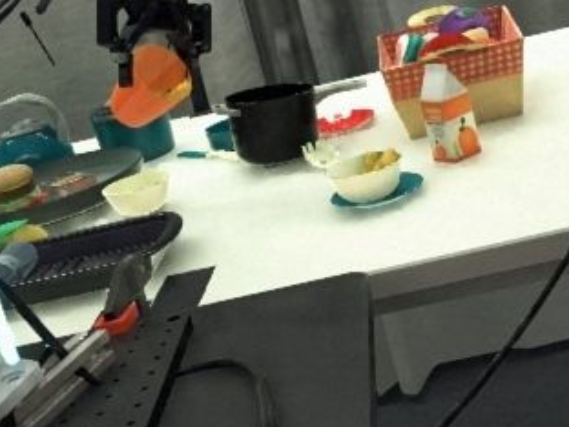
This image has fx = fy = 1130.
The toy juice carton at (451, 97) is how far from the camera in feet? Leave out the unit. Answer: 4.0
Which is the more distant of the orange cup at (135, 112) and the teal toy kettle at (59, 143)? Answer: teal toy kettle
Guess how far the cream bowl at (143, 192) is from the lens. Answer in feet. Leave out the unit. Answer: 4.4
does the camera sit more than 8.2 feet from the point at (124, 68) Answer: no
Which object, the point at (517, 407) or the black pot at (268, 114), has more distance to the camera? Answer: point at (517, 407)
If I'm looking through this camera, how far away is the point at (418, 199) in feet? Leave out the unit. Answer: 3.8
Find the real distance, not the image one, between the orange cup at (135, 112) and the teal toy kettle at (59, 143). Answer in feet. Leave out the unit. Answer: 1.3
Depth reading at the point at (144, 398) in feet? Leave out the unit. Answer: 2.5
